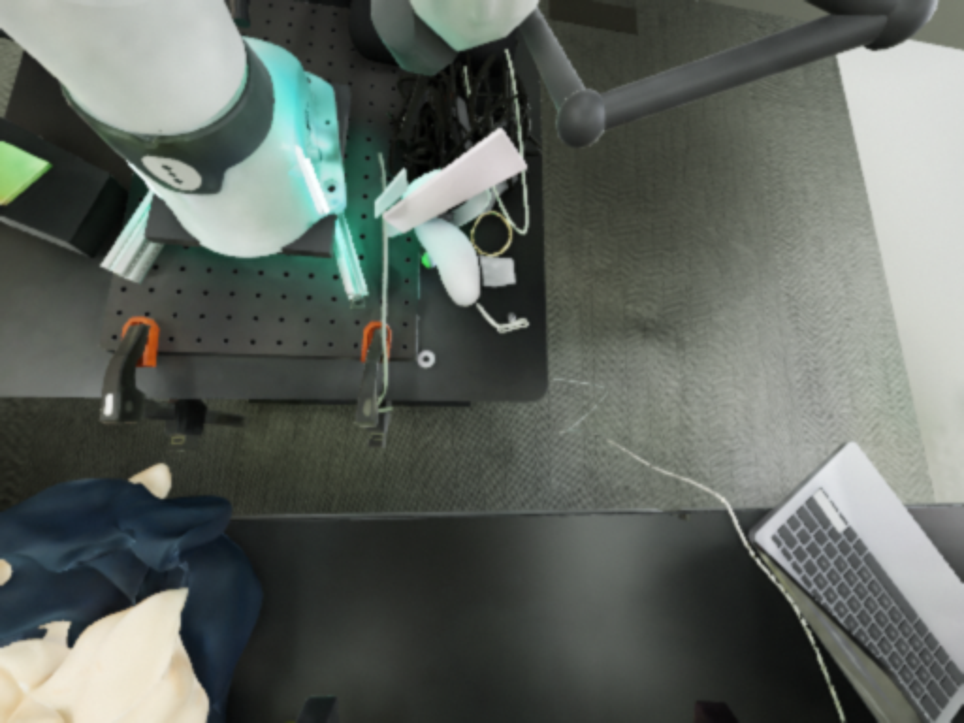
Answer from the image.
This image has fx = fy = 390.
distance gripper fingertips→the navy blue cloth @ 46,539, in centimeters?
The gap is 42.3 cm.

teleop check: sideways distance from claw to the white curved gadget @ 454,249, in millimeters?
It's 36 mm to the left.

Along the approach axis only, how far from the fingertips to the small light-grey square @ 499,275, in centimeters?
Around 36.0 cm forward.

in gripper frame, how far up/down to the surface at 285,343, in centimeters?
The gripper should go 8.8 cm up.

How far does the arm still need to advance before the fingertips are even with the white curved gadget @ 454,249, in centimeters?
Roughly 30.3 cm.

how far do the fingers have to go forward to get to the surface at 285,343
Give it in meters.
0.301 m.

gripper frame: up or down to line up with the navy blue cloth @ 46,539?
Move the gripper down.

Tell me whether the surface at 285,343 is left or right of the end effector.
Hmm, left.

